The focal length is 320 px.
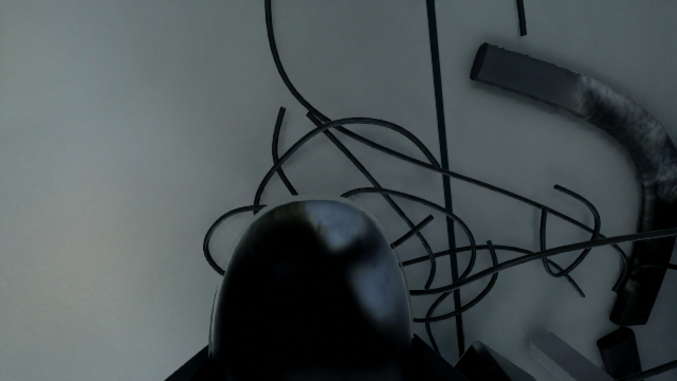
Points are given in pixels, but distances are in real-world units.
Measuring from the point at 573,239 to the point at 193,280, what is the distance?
0.691 ft

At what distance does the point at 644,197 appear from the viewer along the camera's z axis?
0.18 m

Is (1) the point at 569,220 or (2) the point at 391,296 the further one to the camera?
(1) the point at 569,220

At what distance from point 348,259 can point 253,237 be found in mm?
25

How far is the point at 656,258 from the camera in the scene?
188 mm

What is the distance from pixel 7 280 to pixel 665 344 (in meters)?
0.40

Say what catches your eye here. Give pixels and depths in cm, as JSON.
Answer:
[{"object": "thin black cord", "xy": [325, 126], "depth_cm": 13.2}]

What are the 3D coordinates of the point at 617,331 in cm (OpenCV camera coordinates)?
(18.4, 9.3, 21.1)

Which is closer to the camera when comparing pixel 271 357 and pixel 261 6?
pixel 271 357

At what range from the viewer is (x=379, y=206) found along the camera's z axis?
16.0cm

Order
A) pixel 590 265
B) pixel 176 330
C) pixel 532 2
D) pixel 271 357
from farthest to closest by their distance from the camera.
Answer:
pixel 590 265 → pixel 176 330 → pixel 532 2 → pixel 271 357

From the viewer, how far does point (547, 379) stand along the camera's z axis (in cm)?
21.8

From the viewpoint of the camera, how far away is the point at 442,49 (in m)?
0.14

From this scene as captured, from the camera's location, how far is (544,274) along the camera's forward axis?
0.19 m

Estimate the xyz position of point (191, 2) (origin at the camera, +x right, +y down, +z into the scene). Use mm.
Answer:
(-56, -72, 122)

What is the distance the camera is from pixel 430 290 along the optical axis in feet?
0.44

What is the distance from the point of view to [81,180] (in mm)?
135

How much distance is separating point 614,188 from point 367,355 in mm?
183
